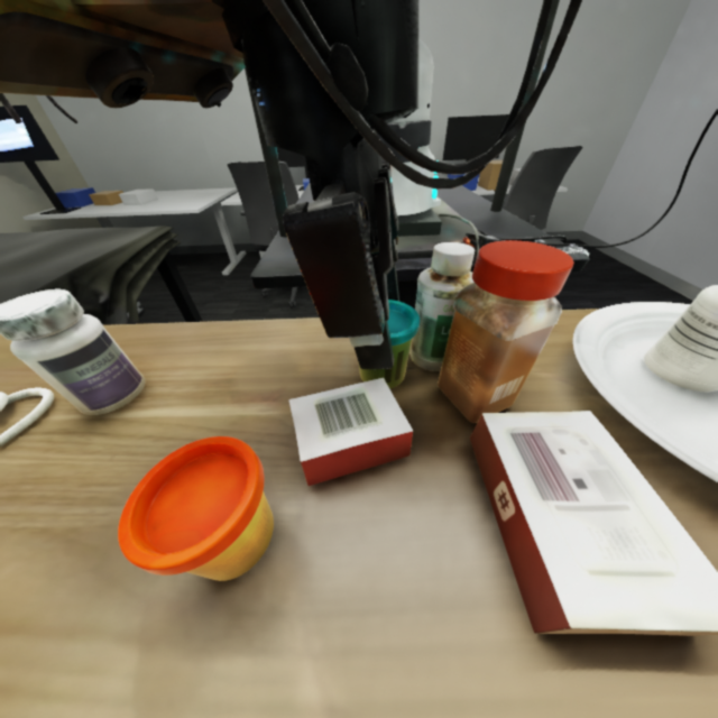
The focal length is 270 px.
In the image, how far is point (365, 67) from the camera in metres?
0.09

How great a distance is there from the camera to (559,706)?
99mm

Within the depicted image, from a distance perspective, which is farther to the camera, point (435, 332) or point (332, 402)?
point (435, 332)

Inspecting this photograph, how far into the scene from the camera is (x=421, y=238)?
549mm

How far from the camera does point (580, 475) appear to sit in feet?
0.43

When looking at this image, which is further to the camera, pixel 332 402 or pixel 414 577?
pixel 332 402

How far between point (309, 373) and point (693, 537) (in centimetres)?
24.4

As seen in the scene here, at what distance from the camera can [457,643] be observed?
0.365 feet

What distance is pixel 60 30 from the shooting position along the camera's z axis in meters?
0.08

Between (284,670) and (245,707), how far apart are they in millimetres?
16

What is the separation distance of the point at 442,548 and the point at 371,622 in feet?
0.15

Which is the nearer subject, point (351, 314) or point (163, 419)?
point (351, 314)

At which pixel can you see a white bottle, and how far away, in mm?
(70, 360), 177 mm

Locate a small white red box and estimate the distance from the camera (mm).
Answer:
(344, 443), 148 mm

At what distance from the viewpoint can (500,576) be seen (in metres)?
0.13

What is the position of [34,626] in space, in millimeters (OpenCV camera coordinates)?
(-142, 117, 119)

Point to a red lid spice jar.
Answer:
(497, 355)

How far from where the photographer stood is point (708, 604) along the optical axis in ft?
0.32

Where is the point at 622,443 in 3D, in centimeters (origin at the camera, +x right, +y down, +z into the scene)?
(16.9, 5.4, 17.5)

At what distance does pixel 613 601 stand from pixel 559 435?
71mm
